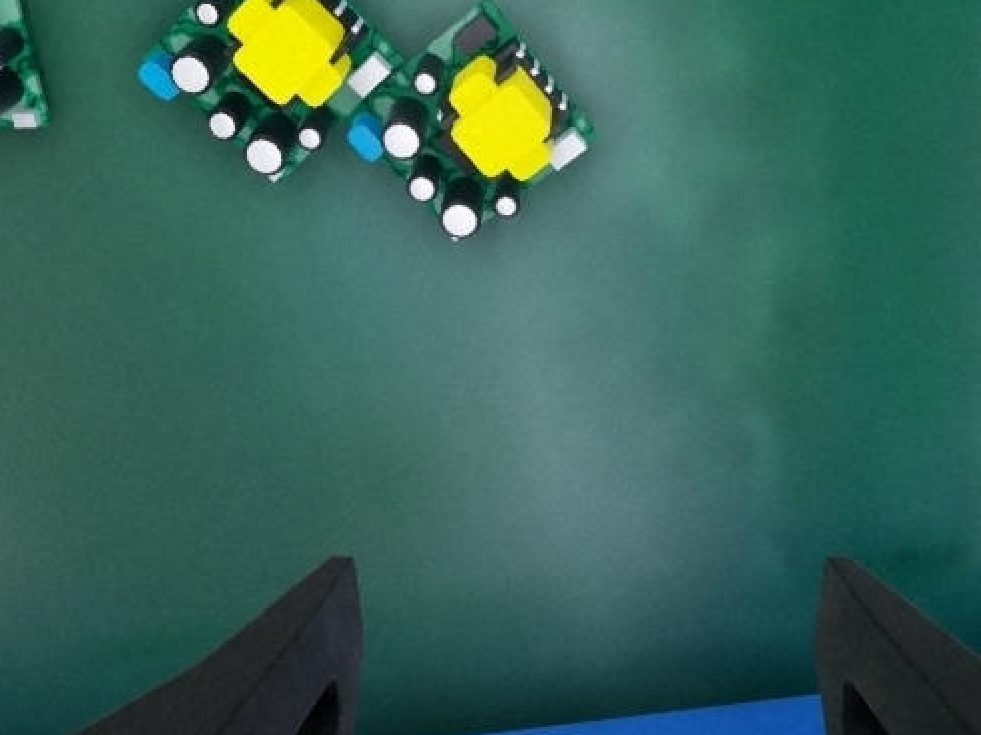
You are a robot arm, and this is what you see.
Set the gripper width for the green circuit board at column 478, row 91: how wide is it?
I'd put it at 0.033 m.
